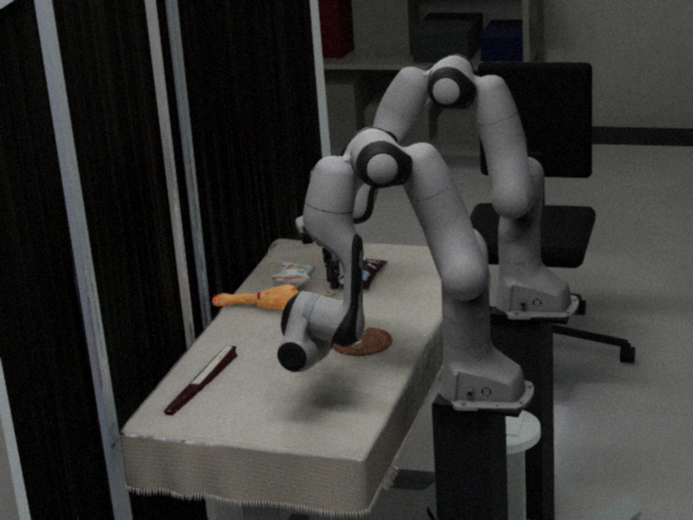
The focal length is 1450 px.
does the rubber chicken seen at <279, 297> sit closer to the lens than point <359, 312> does
nope
what depth is point <459, 502> at
(Unit: m) Digits only.
3.5
how far apart the rubber chicken seen at <279, 297> and point <483, 305>
(Unit: m) Digits only.
0.8
Is it point <429, 208> or point <530, 311> that's farther from the camera?
point <530, 311>
